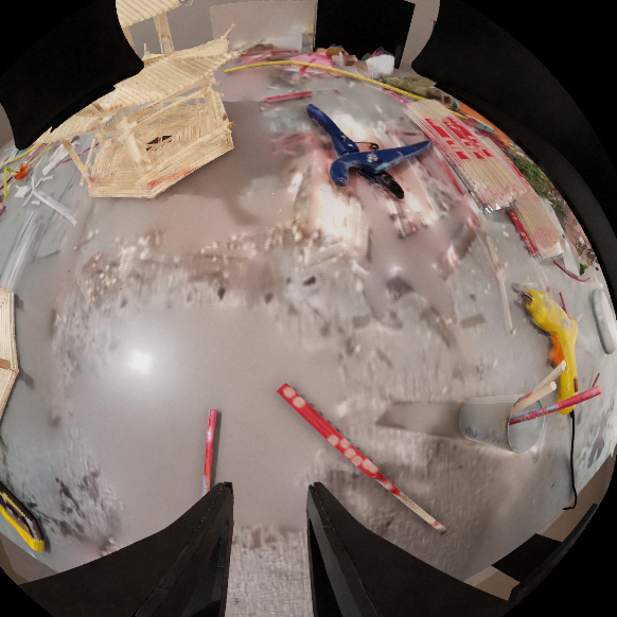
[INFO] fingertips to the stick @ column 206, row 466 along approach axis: 5cm.
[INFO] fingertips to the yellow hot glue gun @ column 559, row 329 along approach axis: 7cm.
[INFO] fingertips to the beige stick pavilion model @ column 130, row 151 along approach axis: 11cm.
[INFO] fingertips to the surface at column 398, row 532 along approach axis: 3cm.
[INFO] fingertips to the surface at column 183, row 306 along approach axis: 11cm.
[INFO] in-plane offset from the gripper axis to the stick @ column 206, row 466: 4cm left, 4cm down.
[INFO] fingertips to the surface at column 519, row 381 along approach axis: 8cm.
